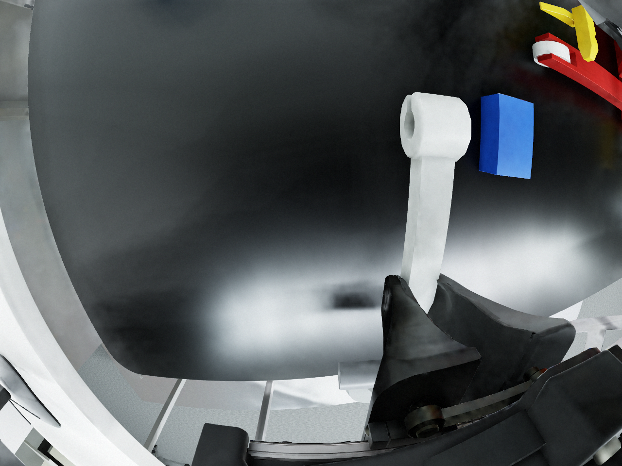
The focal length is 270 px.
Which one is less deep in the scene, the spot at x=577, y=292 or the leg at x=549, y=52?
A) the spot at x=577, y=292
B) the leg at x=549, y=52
B) the leg at x=549, y=52
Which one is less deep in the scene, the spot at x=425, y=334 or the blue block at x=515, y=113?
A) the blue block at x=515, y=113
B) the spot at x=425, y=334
B) the spot at x=425, y=334
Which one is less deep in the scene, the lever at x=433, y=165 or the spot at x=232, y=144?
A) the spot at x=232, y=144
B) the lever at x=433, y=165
B) the lever at x=433, y=165
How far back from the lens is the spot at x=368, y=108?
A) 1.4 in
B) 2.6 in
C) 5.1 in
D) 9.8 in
C) 5.1 in
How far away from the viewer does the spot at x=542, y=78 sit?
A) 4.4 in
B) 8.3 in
A) 4.4 in
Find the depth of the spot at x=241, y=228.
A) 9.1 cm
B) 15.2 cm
B) 15.2 cm
